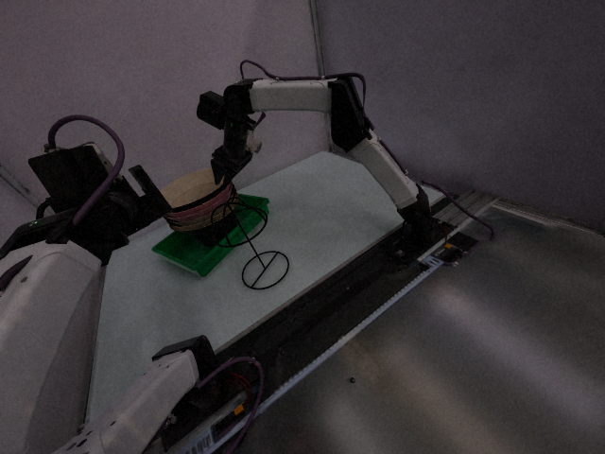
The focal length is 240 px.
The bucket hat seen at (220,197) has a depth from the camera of 731 millimeters.
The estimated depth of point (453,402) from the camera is 388 millimeters.
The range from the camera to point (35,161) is 273 millimeters.
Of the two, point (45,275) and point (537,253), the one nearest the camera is point (45,275).
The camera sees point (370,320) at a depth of 517 millimeters.
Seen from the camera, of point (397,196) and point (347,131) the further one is point (397,196).
